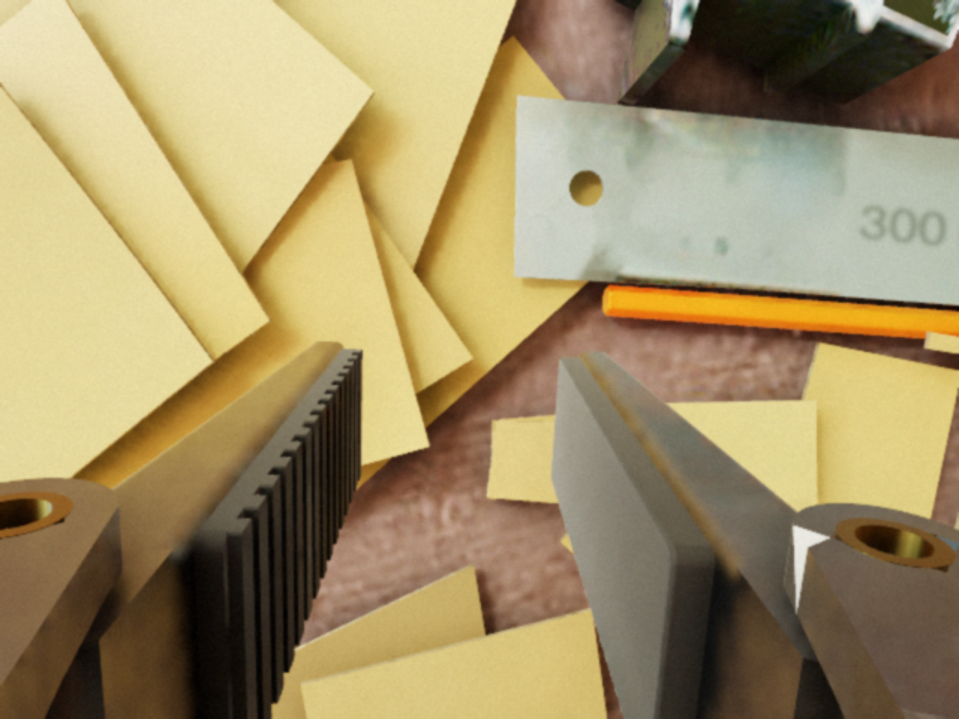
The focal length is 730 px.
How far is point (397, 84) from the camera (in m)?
0.157
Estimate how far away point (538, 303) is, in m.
0.162
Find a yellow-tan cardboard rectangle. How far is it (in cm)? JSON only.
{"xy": [414, 631], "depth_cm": 16.3}
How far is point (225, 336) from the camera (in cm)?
14.4
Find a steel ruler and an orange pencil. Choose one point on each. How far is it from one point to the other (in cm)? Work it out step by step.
Steel ruler: at (907, 186), depth ≈ 16.6 cm
Orange pencil: at (940, 322), depth ≈ 16.8 cm
Gap in the image plane ≈ 3.2 cm
Depth gap = 16.8 - 16.6 = 0.2 cm
Distance = √(gap in the image plane² + depth gap²) = √(3.2² + 0.2²) = 3.2 cm
